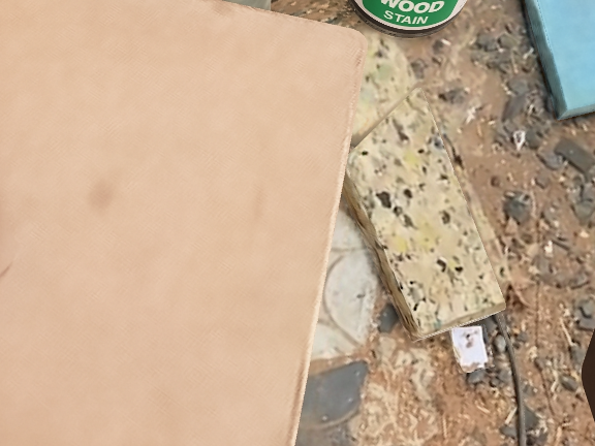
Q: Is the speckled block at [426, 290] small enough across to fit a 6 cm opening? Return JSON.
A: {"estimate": false}
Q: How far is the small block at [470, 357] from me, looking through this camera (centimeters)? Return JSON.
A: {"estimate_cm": 80.2}
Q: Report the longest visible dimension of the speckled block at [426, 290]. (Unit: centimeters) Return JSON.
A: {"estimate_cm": 25.2}
